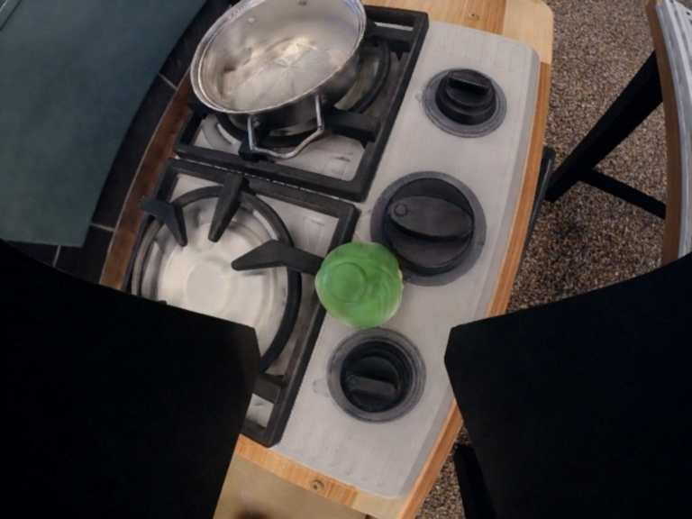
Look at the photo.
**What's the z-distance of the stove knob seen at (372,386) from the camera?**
Approximately 13.9 cm.

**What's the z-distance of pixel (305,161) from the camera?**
Approximately 18.6 cm.

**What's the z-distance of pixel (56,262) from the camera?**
Approximately 17.9 cm.

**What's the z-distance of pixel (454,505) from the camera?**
Approximately 59.8 cm.

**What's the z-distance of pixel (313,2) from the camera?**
Approximately 16.1 cm.

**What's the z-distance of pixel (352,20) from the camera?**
Approximately 15.5 cm.

